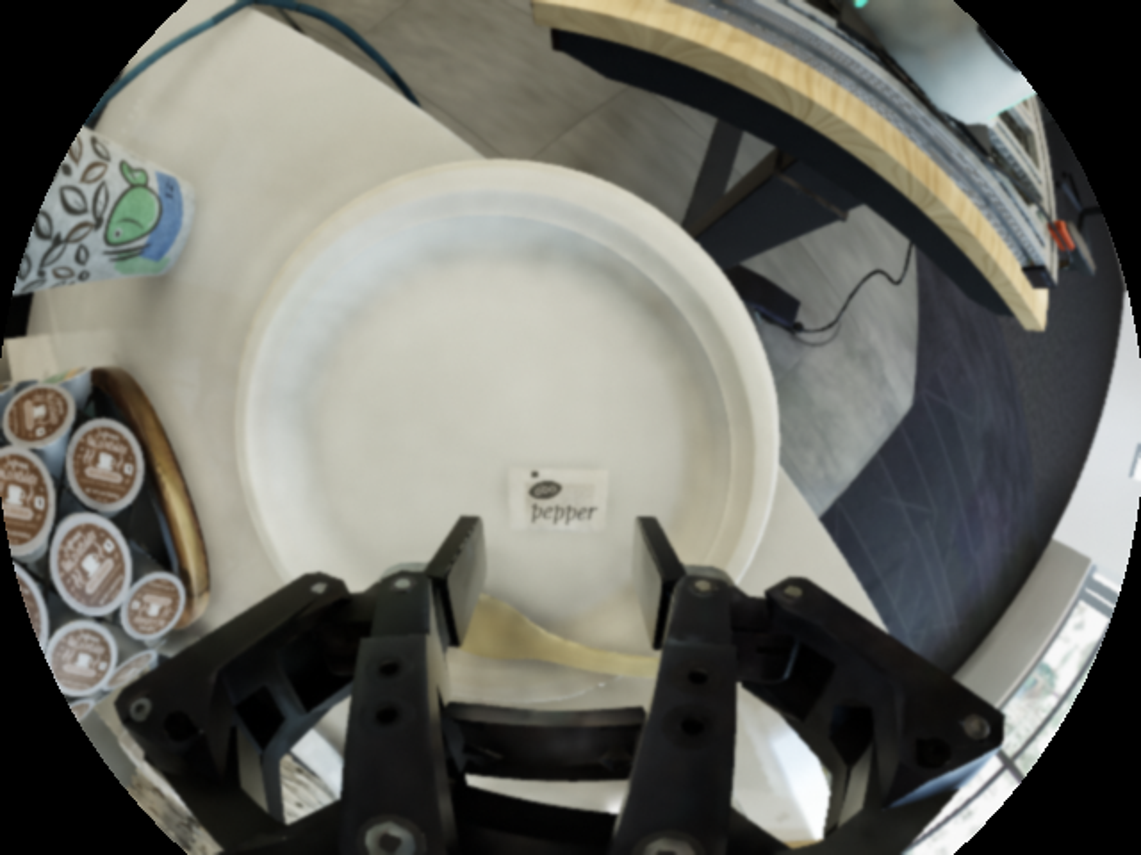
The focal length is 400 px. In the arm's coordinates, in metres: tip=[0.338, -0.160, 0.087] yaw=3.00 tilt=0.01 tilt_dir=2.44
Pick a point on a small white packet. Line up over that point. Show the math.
Small white packet: pixel (562, 512)
Going straight down, the gripper lands at: (560, 506)
Error right in the image ~ 0.000 m
Error up in the image ~ -0.003 m
Image right, in the arm's axes = (cos(yaw), sin(yaw)) = (cos(3.00), sin(3.00)) = (-0.990, 0.141)
Image up, in the arm's axes = (-sin(yaw), cos(yaw)) = (-0.141, -0.990)
Move = error right * image right + error up * image up = 0.000 * (-0.990, 0.141) + (-0.003) * (-0.141, -0.990) = (0.000, 0.003) m
Goal = tip + move = (0.338, -0.160) + (0.000, 0.003) = (0.338, -0.157) m
Distance to move = sqrt(0.000**2 + 0.003**2) = 0.003 m
Lined up before moving (within 0.02 m)? 0.003 < 0.02, so yes
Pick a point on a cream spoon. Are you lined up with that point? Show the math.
Cream spoon: pixel (489, 631)
Going straight down, the gripper lands at: (560, 506)
Error right in the image ~ -0.033 m
Error up in the image ~ -0.063 m
Image right, in the arm's axes = (cos(yaw), sin(yaw)) = (cos(3.00), sin(3.00)) = (-0.990, 0.141)
Image up, in the arm's axes = (-sin(yaw), cos(yaw)) = (-0.141, -0.990)
Move = error right * image right + error up * image up = -0.033 * (-0.990, 0.141) + (-0.063) * (-0.141, -0.990) = (0.042, 0.058) m
Goal = tip + move = (0.338, -0.160) + (0.042, 0.058) = (0.380, -0.102) m
Distance to move = sqrt(0.042**2 + 0.058**2) = 0.072 m
Lined up (within 0.02 m)? 0.072 >= 0.02, so no
